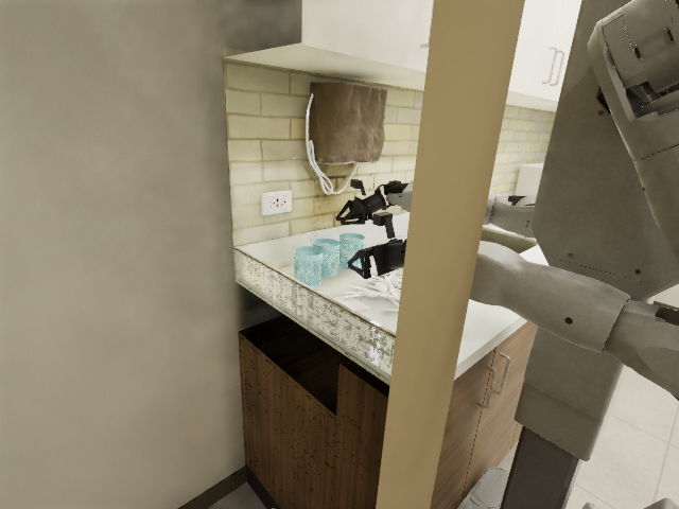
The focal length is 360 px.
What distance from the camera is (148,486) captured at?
117.6 centimetres

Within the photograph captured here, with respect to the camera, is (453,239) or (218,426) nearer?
(453,239)

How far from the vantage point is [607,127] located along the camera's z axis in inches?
24.28

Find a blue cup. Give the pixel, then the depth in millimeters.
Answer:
(327, 273), 1247 millimeters

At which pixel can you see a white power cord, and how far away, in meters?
[309,150], 1.202 meters

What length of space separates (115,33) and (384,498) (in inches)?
41.51

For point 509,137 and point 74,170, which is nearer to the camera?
point 74,170

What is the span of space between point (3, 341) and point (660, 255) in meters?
1.313

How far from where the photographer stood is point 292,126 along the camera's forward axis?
1.166 m

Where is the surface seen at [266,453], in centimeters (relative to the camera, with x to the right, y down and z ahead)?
(-25.4, 69.6, 127.3)

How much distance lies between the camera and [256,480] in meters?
1.402

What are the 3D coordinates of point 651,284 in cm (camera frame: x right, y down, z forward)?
(52.9, 5.1, 61.6)

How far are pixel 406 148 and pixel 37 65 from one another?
1.250m

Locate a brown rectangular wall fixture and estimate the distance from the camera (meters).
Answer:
(341, 135), 1.143 meters

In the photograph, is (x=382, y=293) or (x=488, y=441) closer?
(x=382, y=293)

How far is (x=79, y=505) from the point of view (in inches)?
40.86

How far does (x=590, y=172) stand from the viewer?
64.7 cm

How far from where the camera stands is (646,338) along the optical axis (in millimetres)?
477

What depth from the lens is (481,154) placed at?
18.31 inches

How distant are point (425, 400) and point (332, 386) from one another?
0.491m
